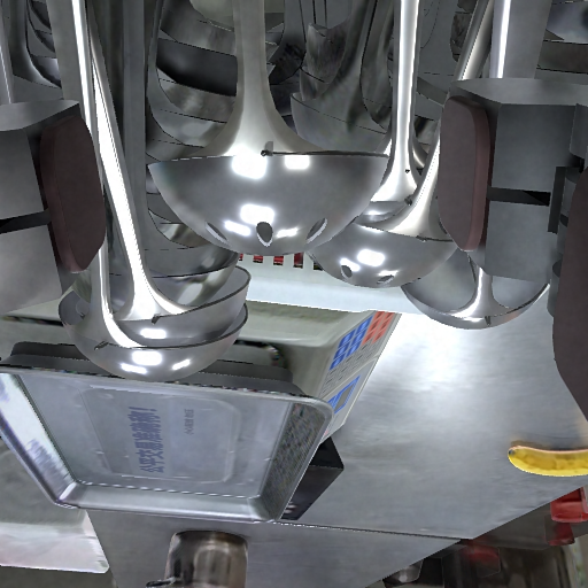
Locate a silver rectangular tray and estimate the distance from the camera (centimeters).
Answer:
(125, 425), 48.4 centimeters

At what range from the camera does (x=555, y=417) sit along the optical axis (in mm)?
747

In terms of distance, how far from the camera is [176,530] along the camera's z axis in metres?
1.38

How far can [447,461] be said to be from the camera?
90.0cm

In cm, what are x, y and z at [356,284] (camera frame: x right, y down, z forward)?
(2.3, -0.4, 22.3)

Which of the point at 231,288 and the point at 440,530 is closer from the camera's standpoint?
the point at 231,288

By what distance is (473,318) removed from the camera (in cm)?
26.6

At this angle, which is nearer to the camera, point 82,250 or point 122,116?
point 82,250

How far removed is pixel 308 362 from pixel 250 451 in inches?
5.24

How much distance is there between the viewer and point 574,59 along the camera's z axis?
0.19 metres

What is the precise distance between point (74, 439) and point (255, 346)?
0.21 m

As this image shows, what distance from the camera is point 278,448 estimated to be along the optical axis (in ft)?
1.67

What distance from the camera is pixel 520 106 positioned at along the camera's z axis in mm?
105

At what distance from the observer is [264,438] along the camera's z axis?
1.618 feet

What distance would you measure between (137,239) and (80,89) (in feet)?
0.16

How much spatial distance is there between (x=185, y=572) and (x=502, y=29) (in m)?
1.36

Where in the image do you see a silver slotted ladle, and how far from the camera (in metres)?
[245, 191], 0.144 metres

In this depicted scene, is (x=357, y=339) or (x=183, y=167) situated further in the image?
(x=357, y=339)

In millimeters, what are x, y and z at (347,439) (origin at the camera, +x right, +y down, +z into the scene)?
(75, 204, 843)
